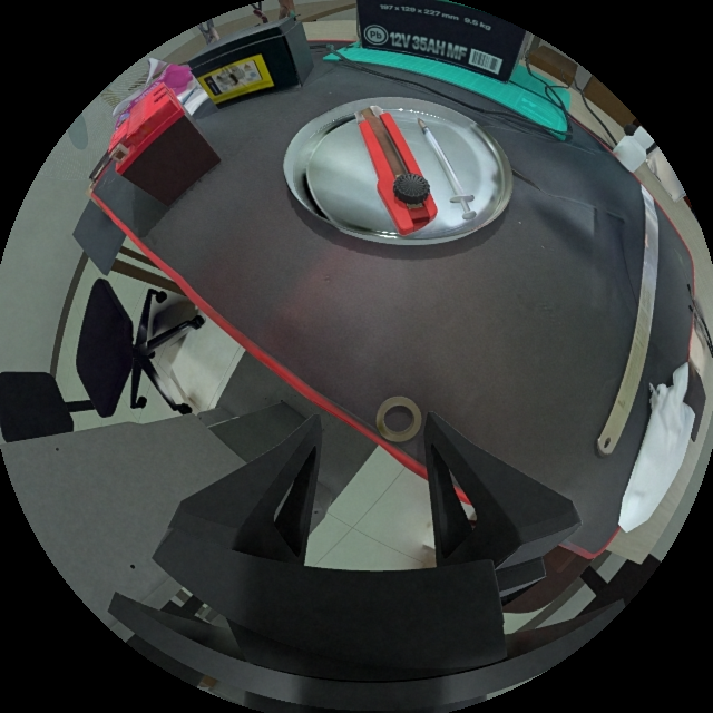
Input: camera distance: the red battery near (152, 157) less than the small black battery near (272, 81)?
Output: Yep
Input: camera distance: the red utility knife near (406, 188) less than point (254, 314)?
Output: Yep
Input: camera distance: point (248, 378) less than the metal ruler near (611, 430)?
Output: Nope
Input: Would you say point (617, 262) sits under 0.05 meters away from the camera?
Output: Nope
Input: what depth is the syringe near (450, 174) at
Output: 12.7 centimeters
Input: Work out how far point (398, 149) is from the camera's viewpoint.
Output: 13.0 centimeters
